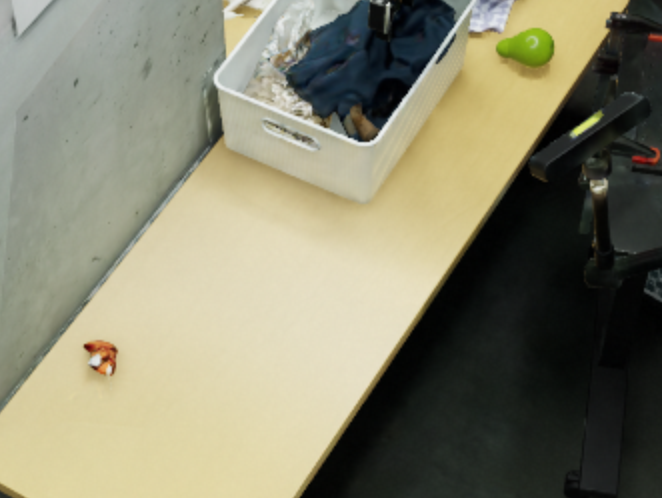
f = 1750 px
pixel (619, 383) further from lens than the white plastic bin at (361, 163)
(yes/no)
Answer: Yes.
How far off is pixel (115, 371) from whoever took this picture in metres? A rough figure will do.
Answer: 2.6
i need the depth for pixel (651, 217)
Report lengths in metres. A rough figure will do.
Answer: 2.7
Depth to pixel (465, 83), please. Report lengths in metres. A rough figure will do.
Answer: 3.0
